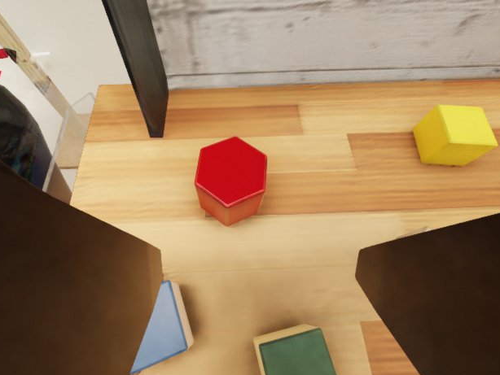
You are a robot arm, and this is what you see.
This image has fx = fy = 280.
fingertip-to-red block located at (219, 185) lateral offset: left 1.5 centimeters
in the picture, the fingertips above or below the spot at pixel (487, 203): below
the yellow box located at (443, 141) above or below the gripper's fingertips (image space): above
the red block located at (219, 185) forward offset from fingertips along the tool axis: 5.4 centimeters
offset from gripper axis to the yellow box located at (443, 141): right 12.4 centimeters, then up 1.9 centimeters
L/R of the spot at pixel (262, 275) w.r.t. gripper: right
